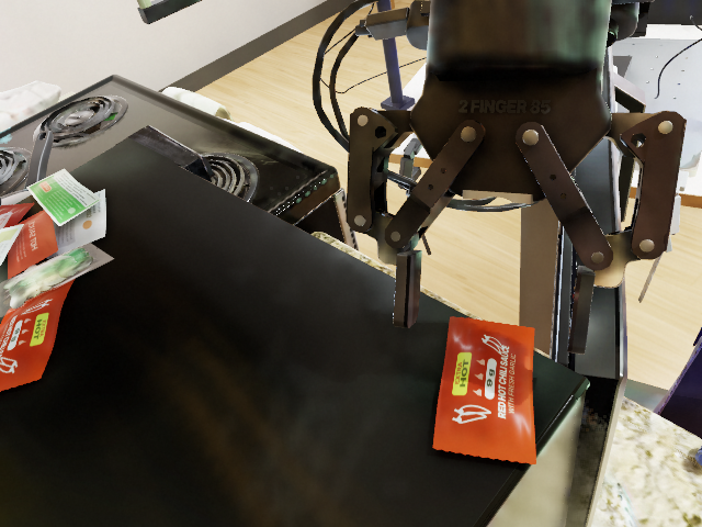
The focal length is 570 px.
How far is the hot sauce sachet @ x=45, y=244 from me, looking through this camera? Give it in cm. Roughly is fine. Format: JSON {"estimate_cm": 43}
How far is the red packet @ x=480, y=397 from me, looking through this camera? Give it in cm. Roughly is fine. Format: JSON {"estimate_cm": 27}
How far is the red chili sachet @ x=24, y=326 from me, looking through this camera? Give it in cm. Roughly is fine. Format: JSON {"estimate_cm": 37}
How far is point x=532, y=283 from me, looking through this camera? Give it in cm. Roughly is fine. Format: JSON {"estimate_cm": 125}
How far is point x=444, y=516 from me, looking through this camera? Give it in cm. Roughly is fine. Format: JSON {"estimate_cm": 24}
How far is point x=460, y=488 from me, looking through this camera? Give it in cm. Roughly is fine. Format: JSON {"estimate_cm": 25}
